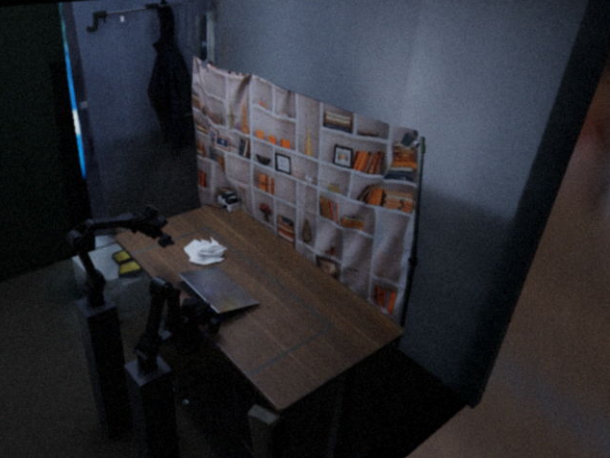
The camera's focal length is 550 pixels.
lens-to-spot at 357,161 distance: 2.49 m
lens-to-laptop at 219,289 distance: 2.64 m
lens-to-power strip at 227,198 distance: 3.32 m
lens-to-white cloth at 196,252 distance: 2.90 m
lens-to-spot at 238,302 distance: 2.57 m
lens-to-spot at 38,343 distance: 3.49 m
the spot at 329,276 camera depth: 2.85 m
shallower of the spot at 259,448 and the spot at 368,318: The spot at 259,448
